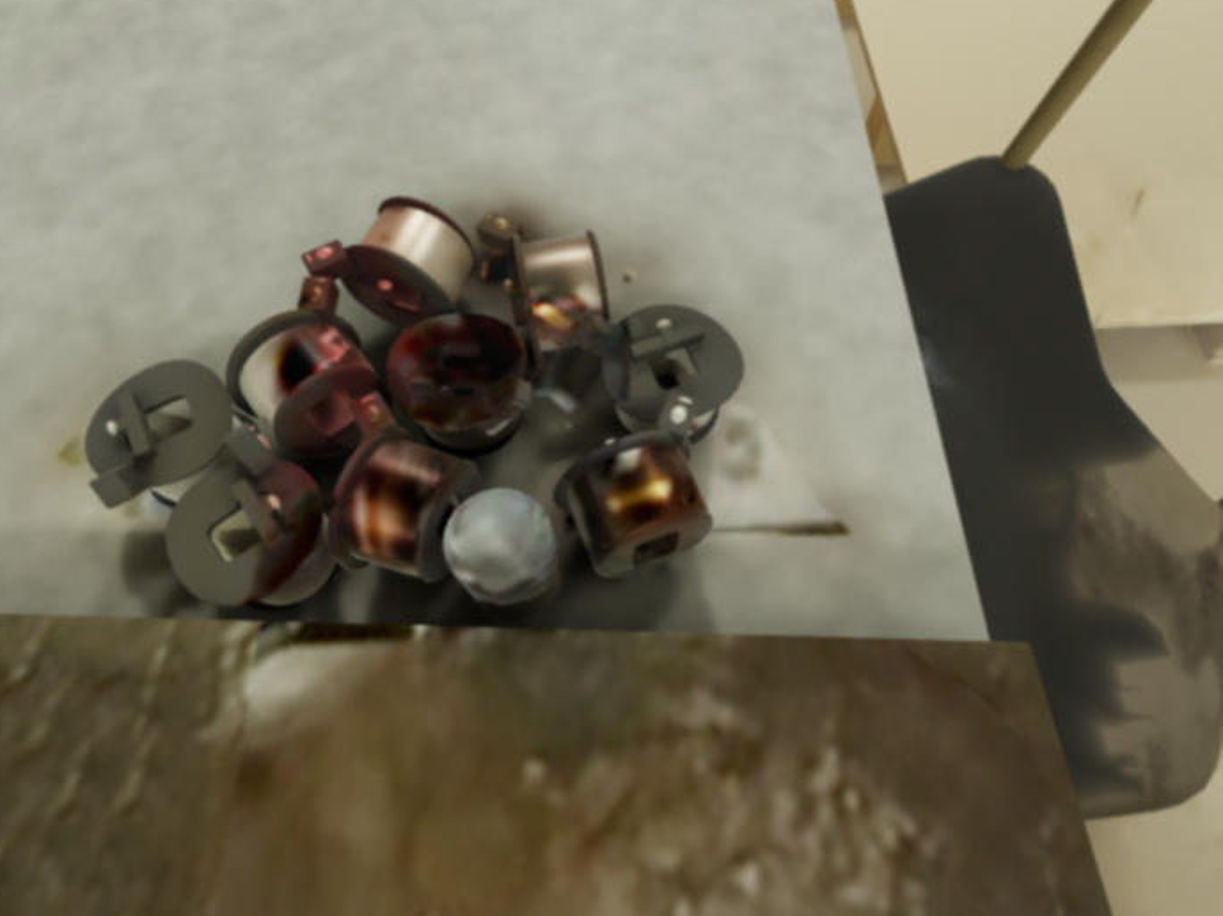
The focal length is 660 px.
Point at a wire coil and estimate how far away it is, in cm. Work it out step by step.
Pixel: (263, 519)
Endpoints: (192, 484), (319, 592)
Size in the image = √((319 − 192)² + (592 − 484)²) = 167 px
Actual size ≈ 3.8 cm
Distance = focal length × actual size / size in the image = 660 × 3.8 / 167 = 15.0 cm
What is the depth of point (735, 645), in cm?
13.4
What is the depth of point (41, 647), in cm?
13.7
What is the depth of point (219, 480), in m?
0.156
